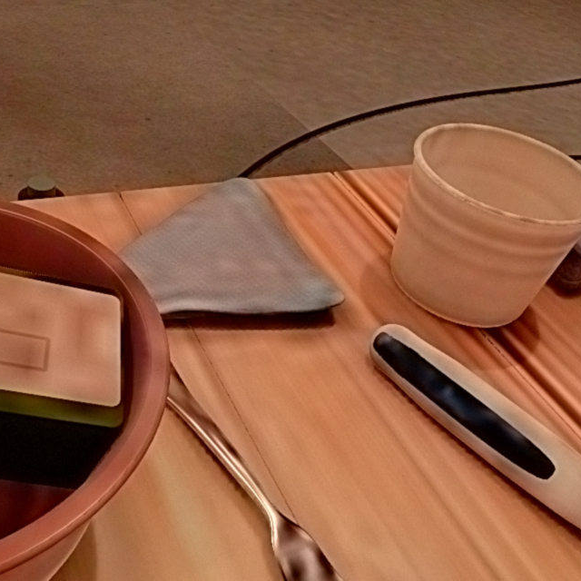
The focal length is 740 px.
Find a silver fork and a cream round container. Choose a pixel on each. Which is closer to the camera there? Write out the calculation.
Silver fork: at (290, 559), depth: about 26.0 cm
Cream round container: at (480, 271), depth: about 36.0 cm
Comparison: 26.0 < 36.0
Closer to the camera: silver fork
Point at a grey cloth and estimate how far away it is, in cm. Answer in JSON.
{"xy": [201, 241], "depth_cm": 39.6}
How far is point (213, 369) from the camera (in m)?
0.336
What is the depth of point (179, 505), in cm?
27.8
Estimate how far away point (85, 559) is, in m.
0.256
